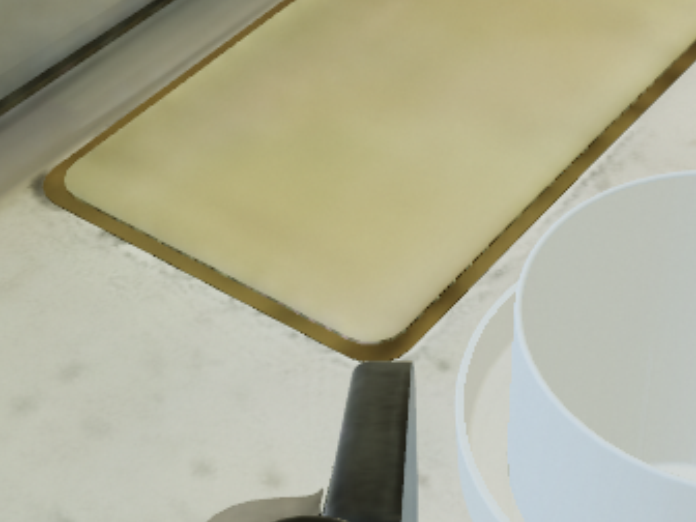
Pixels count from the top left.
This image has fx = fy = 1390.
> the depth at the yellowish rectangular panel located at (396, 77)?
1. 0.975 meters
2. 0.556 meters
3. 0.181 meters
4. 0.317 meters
4
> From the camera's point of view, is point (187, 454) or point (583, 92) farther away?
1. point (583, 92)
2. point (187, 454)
1
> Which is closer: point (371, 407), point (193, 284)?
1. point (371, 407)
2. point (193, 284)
1
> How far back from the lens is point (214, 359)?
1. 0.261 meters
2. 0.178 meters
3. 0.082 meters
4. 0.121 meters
1
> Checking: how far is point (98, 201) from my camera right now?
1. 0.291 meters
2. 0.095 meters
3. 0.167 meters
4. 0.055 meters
1
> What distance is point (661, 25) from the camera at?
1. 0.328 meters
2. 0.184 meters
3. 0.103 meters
1
